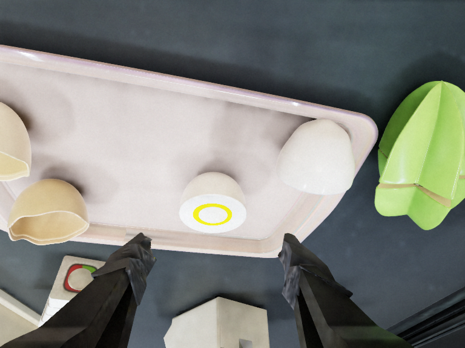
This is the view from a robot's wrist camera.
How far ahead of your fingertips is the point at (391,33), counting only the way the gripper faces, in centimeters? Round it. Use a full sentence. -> In the gripper's forward direction, the gap from the tips to the point at (391,33) measures 3 cm.
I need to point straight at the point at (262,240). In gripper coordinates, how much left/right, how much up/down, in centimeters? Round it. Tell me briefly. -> It's 3 cm to the right and 7 cm down.
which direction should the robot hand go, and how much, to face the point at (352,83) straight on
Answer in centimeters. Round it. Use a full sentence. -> In the plane normal to the approach direction, the tool must move to align with the point at (352,83) by 6 cm to the right and 6 cm up.
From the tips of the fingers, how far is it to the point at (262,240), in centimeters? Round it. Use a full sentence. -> Measured from the fingertips, the point at (262,240) is 11 cm away.
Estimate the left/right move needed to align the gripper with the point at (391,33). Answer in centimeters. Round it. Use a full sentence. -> The lateral move that lines the hand up with the point at (391,33) is 7 cm to the right.
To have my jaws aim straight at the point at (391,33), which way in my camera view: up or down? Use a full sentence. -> Judging by the wrist camera, the tool tip reaches alignment with the point at (391,33) by moving up.
